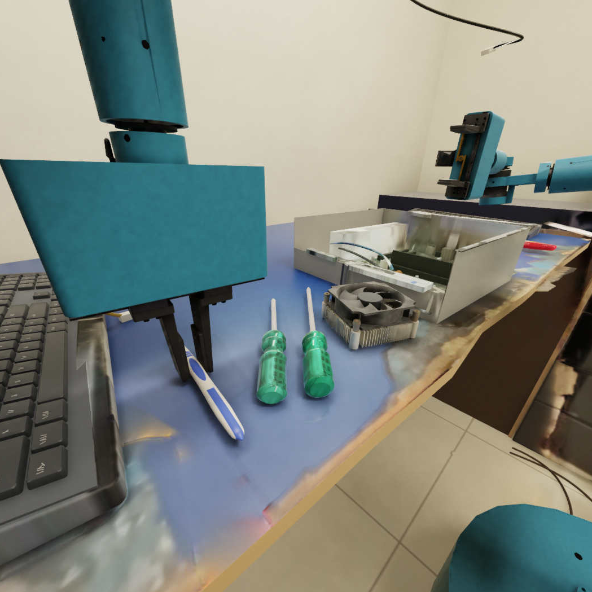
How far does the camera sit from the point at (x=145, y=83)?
0.158 metres
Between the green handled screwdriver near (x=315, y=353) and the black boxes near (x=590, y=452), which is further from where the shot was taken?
The black boxes
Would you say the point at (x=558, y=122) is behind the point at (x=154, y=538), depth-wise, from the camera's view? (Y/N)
Y
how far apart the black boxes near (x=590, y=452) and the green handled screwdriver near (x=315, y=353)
1.358 metres
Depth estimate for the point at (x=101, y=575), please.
0.123 metres
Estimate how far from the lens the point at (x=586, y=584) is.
0.501 metres
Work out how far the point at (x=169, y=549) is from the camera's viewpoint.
0.133 metres
